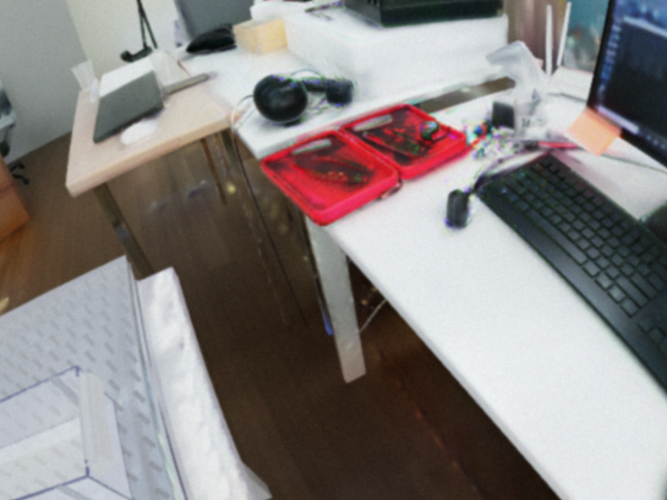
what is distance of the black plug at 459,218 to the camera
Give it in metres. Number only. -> 0.509
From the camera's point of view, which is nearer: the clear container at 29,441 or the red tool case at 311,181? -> clear container
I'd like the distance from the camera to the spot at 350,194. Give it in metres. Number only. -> 0.584
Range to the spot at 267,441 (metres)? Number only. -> 1.049
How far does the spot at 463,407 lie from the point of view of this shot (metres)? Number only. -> 1.043
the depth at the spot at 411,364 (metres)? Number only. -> 1.170
